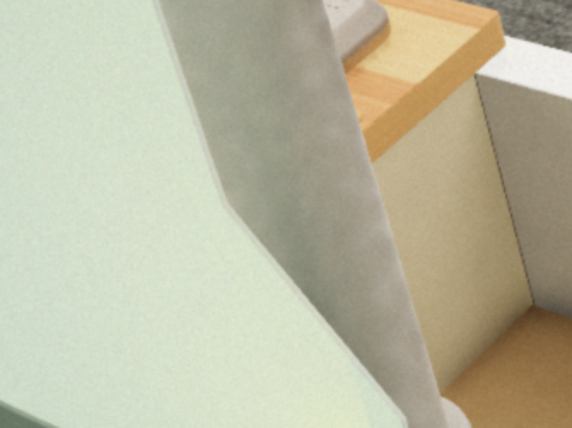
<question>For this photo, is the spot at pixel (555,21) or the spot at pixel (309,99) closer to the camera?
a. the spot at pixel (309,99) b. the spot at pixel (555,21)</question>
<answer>a</answer>
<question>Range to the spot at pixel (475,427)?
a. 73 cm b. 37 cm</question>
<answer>a</answer>
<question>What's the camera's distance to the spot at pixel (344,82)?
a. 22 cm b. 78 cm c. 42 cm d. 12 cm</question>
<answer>c</answer>
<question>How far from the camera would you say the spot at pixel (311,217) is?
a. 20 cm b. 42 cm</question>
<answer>b</answer>
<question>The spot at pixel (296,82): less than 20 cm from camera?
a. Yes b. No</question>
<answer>b</answer>
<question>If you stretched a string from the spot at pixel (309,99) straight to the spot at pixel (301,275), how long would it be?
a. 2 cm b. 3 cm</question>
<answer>b</answer>
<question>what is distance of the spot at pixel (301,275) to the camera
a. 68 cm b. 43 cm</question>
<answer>b</answer>
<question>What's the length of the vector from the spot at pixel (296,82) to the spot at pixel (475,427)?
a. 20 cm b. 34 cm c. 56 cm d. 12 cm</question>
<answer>b</answer>
